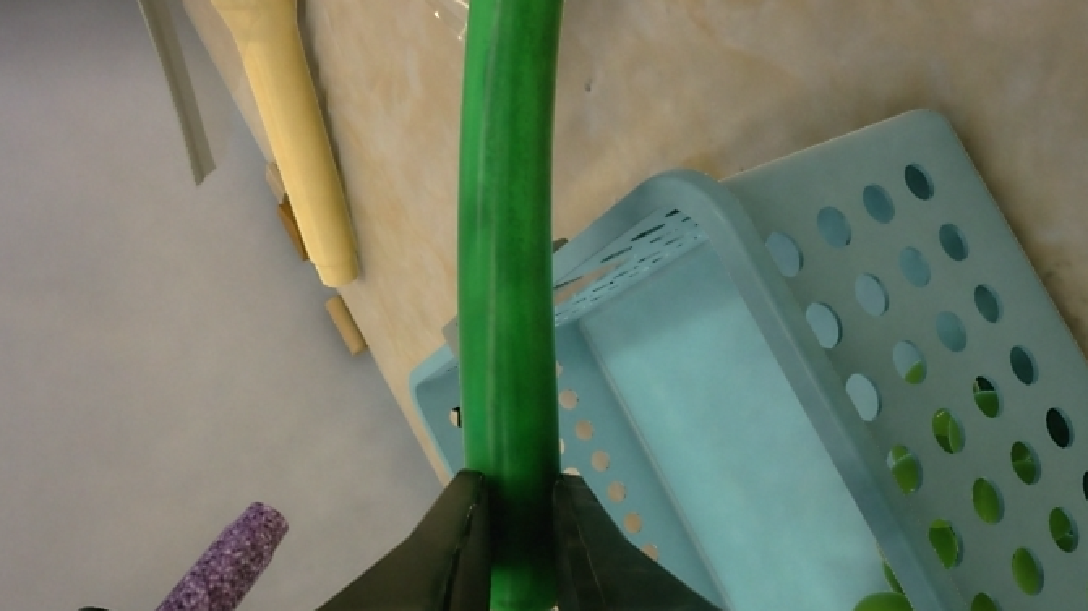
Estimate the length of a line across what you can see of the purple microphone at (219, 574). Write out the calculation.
True span: about 3.5 cm
Opposite edges: (199, 558), (244, 596)
Span in the image = sqrt((244 - 199)^2 + (596 - 558)^2) = 59 px
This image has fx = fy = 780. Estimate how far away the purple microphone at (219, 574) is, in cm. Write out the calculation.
Depth = focal length * true span / span in the image = 780 * 3.5 / 59 = 46.3 cm
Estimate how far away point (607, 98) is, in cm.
28.0
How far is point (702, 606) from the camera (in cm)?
8.3
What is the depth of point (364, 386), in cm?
66.8
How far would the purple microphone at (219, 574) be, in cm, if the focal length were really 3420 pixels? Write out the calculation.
Depth = focal length * true span / span in the image = 3420 * 3.5 / 59 = 202.9 cm
